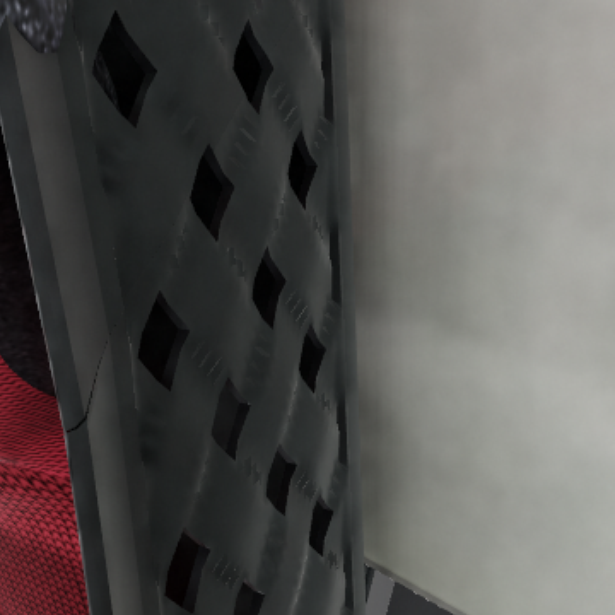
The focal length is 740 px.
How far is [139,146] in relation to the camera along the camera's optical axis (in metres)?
0.063

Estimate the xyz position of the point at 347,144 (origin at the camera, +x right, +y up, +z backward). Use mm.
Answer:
(5, 22, -101)

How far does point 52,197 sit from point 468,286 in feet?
0.256

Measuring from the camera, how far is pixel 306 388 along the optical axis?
97 mm

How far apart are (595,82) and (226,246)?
0.182 ft

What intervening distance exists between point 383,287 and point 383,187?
16mm

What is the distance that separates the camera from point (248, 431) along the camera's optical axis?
0.083 m

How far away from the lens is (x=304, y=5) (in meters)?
0.089

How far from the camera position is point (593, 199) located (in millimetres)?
105

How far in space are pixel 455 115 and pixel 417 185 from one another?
0.038ft

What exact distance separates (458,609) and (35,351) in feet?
0.297

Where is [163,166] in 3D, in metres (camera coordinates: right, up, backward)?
(-0.013, 0.013, -0.066)

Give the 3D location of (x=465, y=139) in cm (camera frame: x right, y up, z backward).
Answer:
(2.2, 2.4, -11.1)

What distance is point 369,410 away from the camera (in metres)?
0.132

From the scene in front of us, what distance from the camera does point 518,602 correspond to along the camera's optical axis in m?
0.127

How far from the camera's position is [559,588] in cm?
12.3

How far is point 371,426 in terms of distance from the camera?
13.2cm
